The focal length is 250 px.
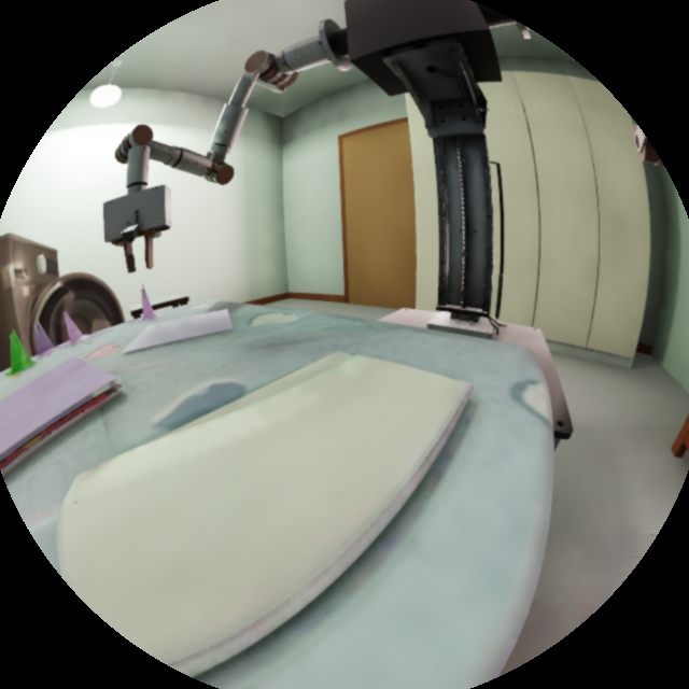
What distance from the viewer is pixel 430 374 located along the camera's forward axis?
14.0 centimetres

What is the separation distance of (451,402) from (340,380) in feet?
0.20

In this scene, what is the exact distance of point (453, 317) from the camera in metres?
0.64

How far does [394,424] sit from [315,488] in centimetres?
4.3

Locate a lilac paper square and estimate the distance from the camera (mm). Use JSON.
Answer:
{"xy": [145, 336], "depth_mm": 277}

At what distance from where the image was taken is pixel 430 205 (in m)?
1.56

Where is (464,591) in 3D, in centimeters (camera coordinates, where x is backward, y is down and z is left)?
(-3.9, 6.6, -3.2)

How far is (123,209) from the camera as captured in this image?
11.73 inches

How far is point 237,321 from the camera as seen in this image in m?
0.33

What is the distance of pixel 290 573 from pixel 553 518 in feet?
2.46

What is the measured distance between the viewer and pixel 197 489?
0.203 ft

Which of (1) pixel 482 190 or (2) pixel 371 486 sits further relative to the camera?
(1) pixel 482 190

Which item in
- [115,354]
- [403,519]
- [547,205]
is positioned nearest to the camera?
[403,519]

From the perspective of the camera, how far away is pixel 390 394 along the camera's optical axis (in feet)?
0.40

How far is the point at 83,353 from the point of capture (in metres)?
0.23

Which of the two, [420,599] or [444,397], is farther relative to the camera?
[444,397]

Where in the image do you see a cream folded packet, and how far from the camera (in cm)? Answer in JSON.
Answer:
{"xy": [308, 453], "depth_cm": 8.3}

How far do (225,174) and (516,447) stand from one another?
32.43 inches

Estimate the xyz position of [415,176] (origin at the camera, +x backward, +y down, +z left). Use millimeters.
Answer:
(-1534, -1248, -522)
